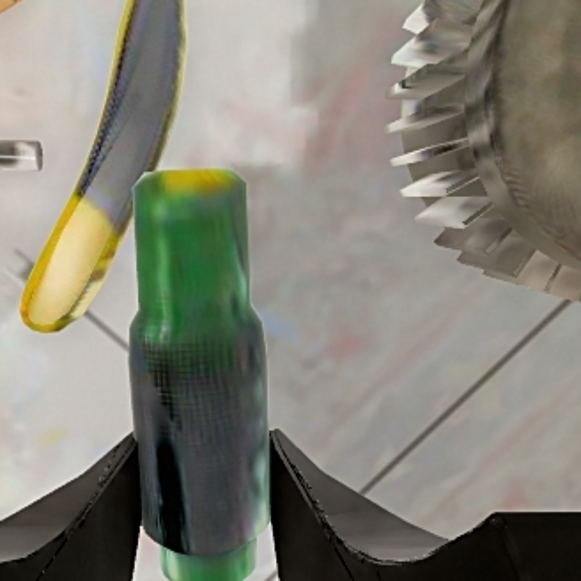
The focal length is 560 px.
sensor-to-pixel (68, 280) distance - 19 centimeters.
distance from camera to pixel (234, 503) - 13 centimeters.
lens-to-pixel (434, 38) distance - 17 centimeters.
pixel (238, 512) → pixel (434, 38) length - 14 centimeters.
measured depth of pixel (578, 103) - 15 centimeters.
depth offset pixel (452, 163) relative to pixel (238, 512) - 6 centimeters.
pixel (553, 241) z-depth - 16 centimeters.
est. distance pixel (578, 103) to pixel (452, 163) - 4 centimeters.
